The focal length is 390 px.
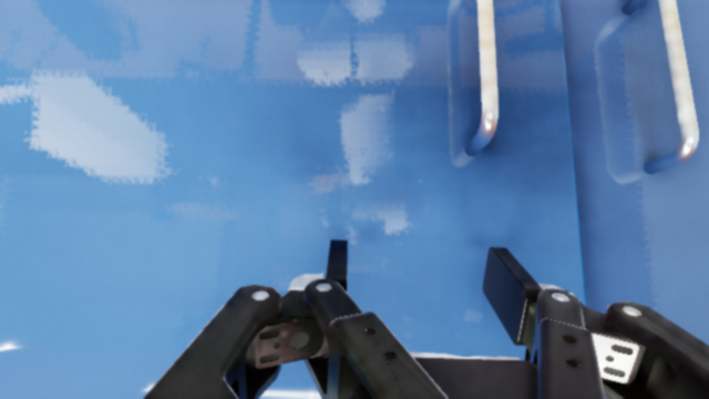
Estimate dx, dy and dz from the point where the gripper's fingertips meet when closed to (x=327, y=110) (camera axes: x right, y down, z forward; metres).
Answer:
(-0.040, -0.071, 0.029)

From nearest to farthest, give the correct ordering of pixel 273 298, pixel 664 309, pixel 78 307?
1. pixel 273 298
2. pixel 78 307
3. pixel 664 309

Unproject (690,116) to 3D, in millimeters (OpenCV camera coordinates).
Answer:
(165, -41, 194)

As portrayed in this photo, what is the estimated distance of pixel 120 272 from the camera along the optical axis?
0.588 ft

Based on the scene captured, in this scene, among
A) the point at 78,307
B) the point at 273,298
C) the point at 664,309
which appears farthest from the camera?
the point at 664,309

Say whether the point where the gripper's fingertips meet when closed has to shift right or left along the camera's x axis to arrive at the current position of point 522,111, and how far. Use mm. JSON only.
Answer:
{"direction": "right", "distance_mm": 61}

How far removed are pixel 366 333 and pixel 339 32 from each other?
0.17 m

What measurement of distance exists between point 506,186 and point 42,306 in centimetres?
22.1

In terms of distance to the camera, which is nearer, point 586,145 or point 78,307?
point 78,307

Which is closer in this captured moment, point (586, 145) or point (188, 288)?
point (188, 288)

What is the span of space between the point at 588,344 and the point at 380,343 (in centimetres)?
4.9

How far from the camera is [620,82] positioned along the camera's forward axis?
23.1 cm

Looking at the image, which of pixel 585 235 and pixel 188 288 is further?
pixel 585 235

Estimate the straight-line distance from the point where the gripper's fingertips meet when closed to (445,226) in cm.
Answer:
2.8

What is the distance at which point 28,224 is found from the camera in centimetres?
18.3

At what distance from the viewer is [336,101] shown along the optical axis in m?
0.20

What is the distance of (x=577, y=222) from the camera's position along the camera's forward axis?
0.19 meters

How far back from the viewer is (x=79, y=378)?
0.554 ft

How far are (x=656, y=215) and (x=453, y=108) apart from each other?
12.6 cm

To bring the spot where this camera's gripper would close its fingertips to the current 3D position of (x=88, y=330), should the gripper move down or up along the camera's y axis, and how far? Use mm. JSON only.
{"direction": "down", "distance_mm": 31}

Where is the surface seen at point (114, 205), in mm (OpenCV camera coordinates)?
(-113, 3, 186)

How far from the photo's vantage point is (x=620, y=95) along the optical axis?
0.751 ft

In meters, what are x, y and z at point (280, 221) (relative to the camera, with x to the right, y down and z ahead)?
(-0.035, 0.010, 0.187)

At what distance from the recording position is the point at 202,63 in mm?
204

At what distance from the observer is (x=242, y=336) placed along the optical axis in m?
0.10

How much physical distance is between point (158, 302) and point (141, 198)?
0.161ft

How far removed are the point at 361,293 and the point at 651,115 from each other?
0.20 m
